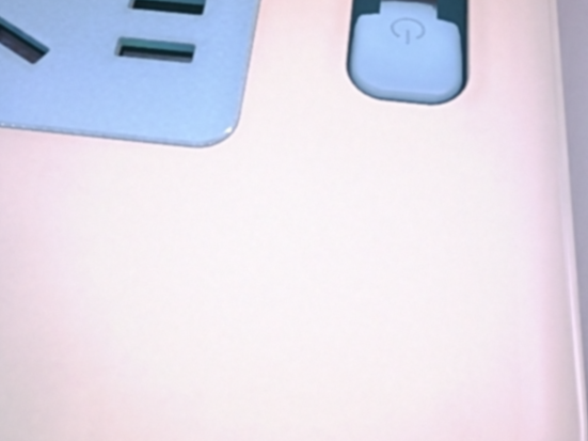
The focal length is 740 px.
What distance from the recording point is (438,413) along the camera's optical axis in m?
0.056

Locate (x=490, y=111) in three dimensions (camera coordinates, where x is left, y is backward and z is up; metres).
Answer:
(-0.018, -0.070, 0.010)

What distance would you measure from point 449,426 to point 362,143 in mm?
26

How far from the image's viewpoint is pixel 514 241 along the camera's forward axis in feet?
0.209

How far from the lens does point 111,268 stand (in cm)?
6.1

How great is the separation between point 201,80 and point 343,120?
0.014 m

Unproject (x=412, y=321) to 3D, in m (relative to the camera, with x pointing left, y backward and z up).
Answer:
(-0.010, -0.060, -0.008)

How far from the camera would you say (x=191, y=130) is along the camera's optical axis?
68 mm

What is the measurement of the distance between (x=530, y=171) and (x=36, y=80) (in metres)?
0.047

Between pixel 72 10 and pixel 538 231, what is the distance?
0.164ft

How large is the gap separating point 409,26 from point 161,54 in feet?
0.083

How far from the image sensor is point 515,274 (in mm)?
62

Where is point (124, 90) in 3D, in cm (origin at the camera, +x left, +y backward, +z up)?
(1.6, -7.0, 1.2)

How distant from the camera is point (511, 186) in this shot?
0.218ft

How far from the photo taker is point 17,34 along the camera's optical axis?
7.6 cm

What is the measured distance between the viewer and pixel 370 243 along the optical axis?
0.063m

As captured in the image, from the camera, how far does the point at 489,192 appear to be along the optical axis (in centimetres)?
6.6

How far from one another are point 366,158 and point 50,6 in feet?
0.118
